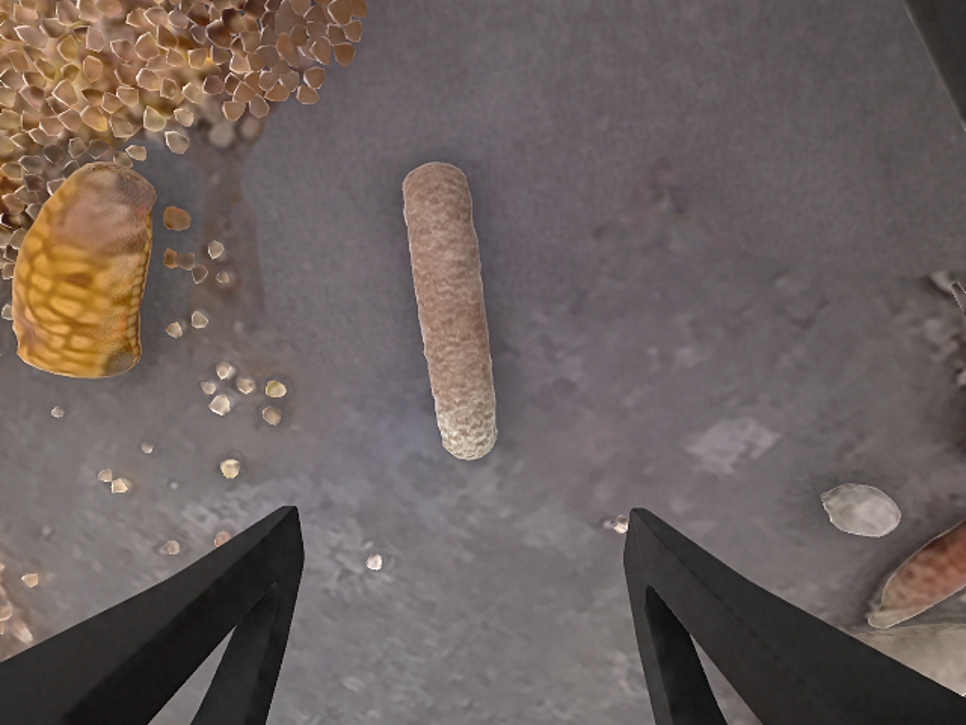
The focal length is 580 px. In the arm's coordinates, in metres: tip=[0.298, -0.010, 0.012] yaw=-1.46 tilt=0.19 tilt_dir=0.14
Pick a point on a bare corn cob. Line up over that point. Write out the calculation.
Bare corn cob: at (452, 286)
Going straight down, the gripper lands at: (471, 385)
Error right in the picture ≈ -0.007 m
Error up in the picture ≈ 0.037 m
Picture right, in the arm's axes = (cos(yaw), sin(yaw)) = (cos(-1.46), sin(-1.46)) = (0.111, -0.994)
Picture up, in the arm's axes = (-sin(yaw), cos(yaw)) = (0.994, 0.111)
Move = error right × picture right + error up × picture up = -0.007 × (0.111, -0.994) + 0.037 × (0.994, 0.111) = (0.036, 0.011) m
Target = tip + move = (0.298, -0.010) + (0.036, 0.011) = (0.334, 0.001) m
Distance to move = √(0.036² + 0.011²) = 0.038 m
Lined up to begin with (within 0.02 m)? 0.038 ≥ 0.02, so no
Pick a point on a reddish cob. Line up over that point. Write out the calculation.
Reddish cob: at (926, 582)
Going straight down, the gripper lands at: (471, 385)
Error right in the picture ≈ 0.198 m
Error up in the picture ≈ -0.092 m
Picture right, in the arm's axes = (cos(yaw), sin(yaw)) = (cos(-1.46), sin(-1.46)) = (0.111, -0.994)
Picture up, in the arm's axes = (-sin(yaw), cos(yaw)) = (0.994, 0.111)
Move = error right × picture right + error up × picture up = 0.198 × (0.111, -0.994) + (-0.092) × (0.994, 0.111) = (-0.069, -0.207) m
Target = tip + move = (0.298, -0.010) + (-0.069, -0.207) = (0.229, -0.217) m
Distance to move = √((-0.069)² + (-0.207)²) = 0.218 m
Lined up to begin with (within 0.02 m)? 0.218 ≥ 0.02, so no
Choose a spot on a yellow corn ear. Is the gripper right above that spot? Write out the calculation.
Yellow corn ear: at (64, 263)
Going straight down, the gripper lands at: (471, 385)
Error right in the picture ≈ -0.137 m
Error up in the picture ≈ 0.044 m
Picture right, in the arm's axes = (cos(yaw), sin(yaw)) = (cos(-1.46), sin(-1.46)) = (0.111, -0.994)
Picture up, in the arm's axes = (-sin(yaw), cos(yaw)) = (0.994, 0.111)
Move = error right × picture right + error up × picture up = -0.137 × (0.111, -0.994) + 0.044 × (0.994, 0.111) = (0.029, 0.141) m
Target = tip + move = (0.298, -0.010) + (0.029, 0.141) = (0.327, 0.131) m
Distance to move = √(0.029² + 0.141²) = 0.144 m
Lined up (within 0.02 m)? 0.144 ≥ 0.02, so no
